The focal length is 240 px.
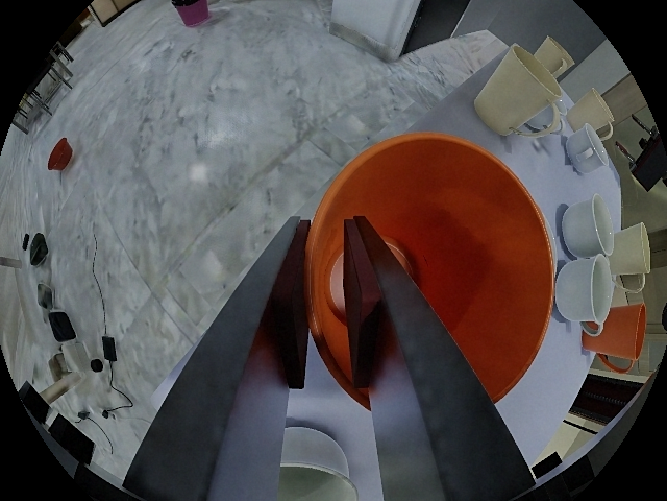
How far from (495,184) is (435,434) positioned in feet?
0.27

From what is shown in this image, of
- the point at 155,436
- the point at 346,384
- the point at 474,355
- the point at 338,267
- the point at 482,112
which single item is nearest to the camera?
the point at 155,436

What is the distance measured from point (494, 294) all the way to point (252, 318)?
9.7 centimetres

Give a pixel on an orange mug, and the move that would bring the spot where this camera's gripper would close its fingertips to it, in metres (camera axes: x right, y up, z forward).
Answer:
(586, 337), offset (0.386, -0.131, 0.121)

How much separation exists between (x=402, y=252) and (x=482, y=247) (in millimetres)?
68

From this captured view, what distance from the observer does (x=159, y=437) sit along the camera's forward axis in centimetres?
1.1

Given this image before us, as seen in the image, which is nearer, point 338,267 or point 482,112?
point 338,267

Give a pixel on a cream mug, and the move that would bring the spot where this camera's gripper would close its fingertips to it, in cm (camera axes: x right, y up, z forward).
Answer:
[513,102], offset (20.8, 17.0, 10.5)

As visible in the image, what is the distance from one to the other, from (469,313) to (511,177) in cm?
6.3

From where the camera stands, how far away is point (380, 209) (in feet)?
0.36

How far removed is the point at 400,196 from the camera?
99 mm

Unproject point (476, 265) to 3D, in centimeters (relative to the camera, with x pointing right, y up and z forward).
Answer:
(6.6, -0.7, 9.7)

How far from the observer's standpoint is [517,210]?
0.07m

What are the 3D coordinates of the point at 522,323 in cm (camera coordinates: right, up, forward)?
(6.7, -2.6, 6.3)

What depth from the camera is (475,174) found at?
70 mm

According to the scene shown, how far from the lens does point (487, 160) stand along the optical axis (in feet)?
0.20

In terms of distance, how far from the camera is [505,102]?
7.45 inches

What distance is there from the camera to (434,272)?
13.5cm

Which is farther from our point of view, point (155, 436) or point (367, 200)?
point (367, 200)

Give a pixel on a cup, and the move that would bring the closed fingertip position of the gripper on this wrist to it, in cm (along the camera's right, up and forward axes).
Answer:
[584, 161], offset (43.2, 15.4, 14.9)
